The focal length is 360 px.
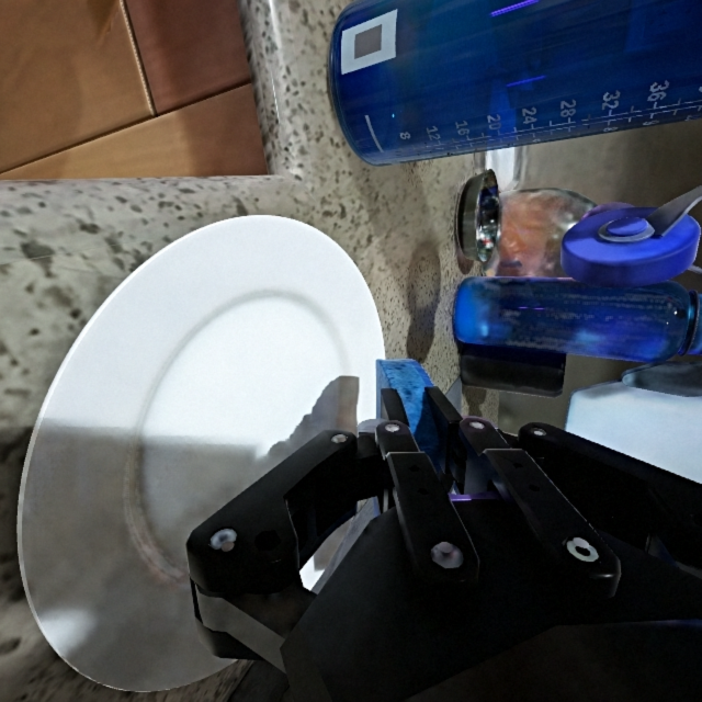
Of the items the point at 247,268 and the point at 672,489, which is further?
the point at 247,268

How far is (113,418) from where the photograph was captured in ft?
0.403

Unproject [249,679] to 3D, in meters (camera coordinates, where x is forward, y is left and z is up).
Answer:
(0.219, 0.061, -0.197)

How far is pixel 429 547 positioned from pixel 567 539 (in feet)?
0.090

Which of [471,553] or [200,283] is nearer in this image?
[471,553]

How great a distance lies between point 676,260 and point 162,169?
14.39 inches

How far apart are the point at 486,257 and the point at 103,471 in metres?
0.489

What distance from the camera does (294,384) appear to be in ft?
0.708

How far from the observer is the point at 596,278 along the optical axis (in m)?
0.214

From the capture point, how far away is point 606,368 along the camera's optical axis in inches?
28.83

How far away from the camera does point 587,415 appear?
444 mm

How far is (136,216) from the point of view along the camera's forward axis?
136 mm

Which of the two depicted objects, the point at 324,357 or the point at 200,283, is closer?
the point at 200,283

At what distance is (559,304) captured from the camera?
41.2 centimetres

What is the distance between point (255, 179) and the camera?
0.621 feet

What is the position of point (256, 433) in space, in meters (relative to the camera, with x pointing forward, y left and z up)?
(0.194, 0.051, -0.044)

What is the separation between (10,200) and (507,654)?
0.514 feet
